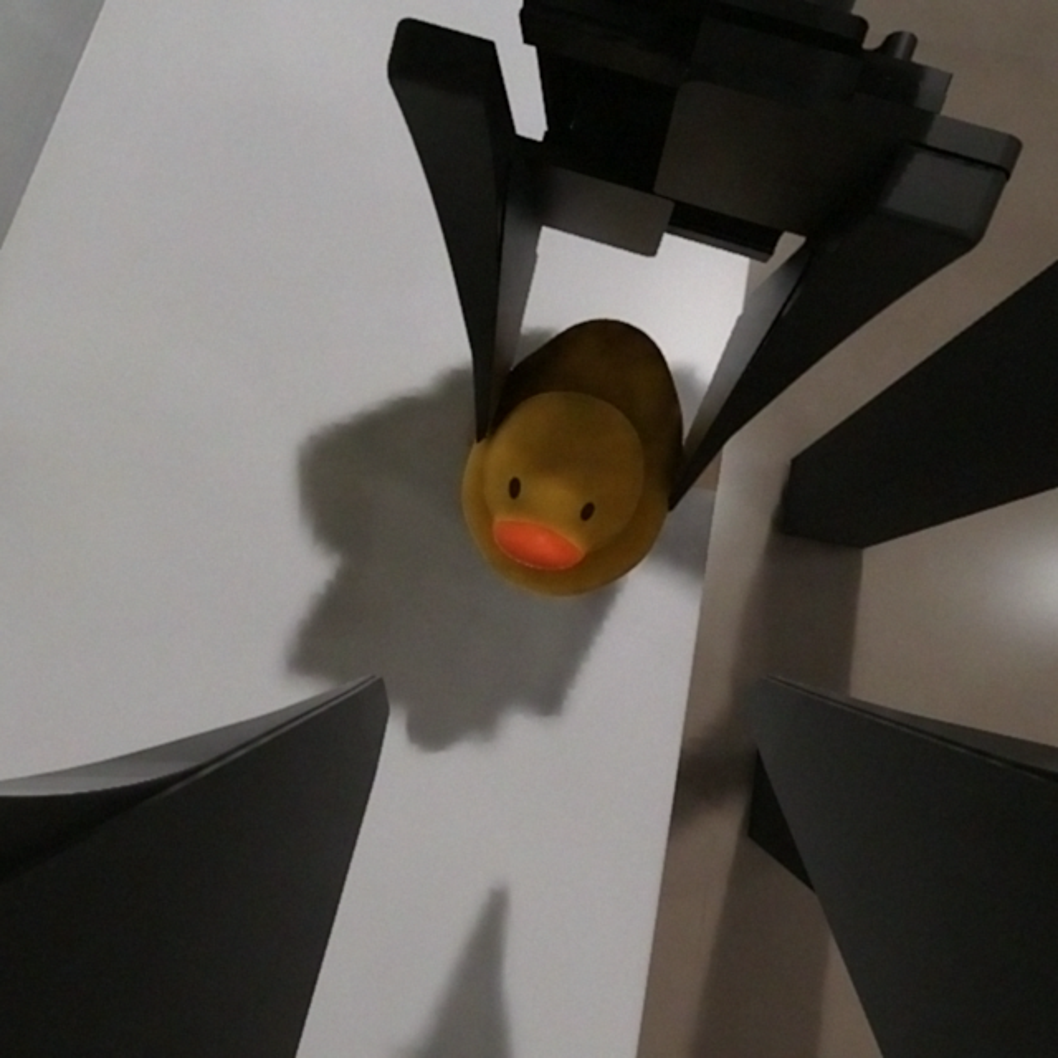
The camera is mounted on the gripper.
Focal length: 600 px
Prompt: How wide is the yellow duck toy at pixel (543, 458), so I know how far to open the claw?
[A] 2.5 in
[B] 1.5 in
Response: A

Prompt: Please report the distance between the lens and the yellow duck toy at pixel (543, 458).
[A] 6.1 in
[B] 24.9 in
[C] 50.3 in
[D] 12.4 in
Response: A

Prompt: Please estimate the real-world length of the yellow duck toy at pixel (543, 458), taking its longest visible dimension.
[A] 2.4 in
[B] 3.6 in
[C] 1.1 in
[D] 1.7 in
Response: B

